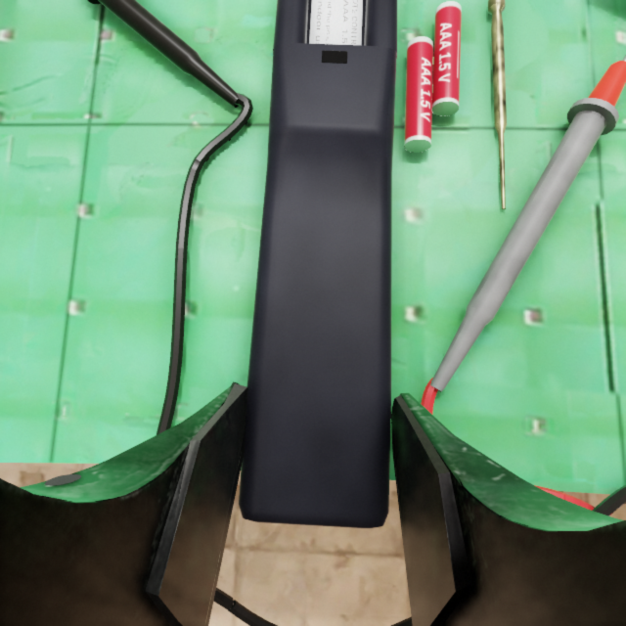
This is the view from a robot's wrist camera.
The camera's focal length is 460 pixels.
Along the gripper's axis, how far is the red battery seen at column 450, row 34 ahead of the jaws?
roughly 11.8 centimeters

how far left or right do the fingers have to go to be in line with the red battery seen at column 450, row 34
4.5 centimeters to the right

How far should the hand move laterally to line up with the grey multimeter probe seen at column 583, row 121?
9.1 centimeters to the right

Which way must you shift to be aligned with the black multimeter probe seen at column 160, row 30: left or right?
left

Suppose you drive the end effector forward by 5 centimeters. Would you still come up short of the black multimeter probe seen at column 160, row 30?
yes

Would the hand remain short of the grey multimeter probe seen at column 583, row 121 following a 4 centimeters forward move along its axis?
yes

